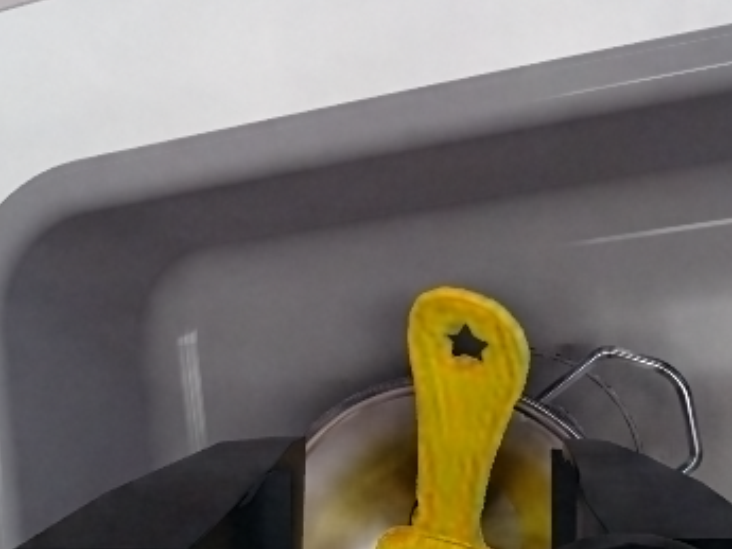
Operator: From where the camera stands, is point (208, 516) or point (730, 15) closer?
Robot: point (208, 516)
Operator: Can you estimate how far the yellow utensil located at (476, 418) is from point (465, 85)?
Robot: 7.5 centimeters
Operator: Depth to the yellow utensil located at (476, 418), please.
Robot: 16.9 centimeters
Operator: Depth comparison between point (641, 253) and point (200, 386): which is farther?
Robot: point (200, 386)
